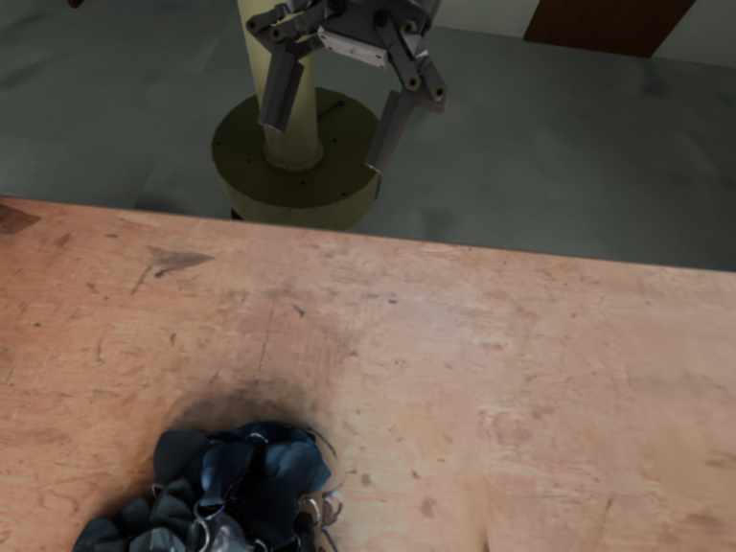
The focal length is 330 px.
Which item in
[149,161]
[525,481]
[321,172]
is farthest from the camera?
[149,161]

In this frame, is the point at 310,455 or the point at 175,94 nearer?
the point at 310,455

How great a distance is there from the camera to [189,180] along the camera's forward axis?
4.656 ft

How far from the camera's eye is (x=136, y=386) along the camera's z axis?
0.340m

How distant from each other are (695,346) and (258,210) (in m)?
0.996

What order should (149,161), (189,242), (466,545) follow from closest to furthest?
1. (466,545)
2. (189,242)
3. (149,161)

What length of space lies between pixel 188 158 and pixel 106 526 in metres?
1.518

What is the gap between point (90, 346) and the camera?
1.164 ft

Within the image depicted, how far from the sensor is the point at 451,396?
14.38 inches

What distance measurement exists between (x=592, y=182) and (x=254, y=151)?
1592 mm

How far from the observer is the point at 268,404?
344 mm

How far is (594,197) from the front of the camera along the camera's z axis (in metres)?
1.600

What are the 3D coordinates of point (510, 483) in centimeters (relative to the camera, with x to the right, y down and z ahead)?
(14.2, 20.6, 33.1)

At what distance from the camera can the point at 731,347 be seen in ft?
1.401

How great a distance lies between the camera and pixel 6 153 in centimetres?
139.5

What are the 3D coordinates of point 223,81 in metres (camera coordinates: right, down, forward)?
(-0.759, -1.022, 1.750)

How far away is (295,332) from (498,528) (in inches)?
10.95

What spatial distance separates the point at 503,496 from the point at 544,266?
28.8 cm

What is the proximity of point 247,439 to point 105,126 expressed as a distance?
182.0 centimetres

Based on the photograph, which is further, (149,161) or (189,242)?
(149,161)

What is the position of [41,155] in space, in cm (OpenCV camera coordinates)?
(-138.3, -51.0, 140.8)

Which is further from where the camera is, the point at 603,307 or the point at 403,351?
the point at 603,307

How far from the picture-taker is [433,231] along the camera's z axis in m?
1.413
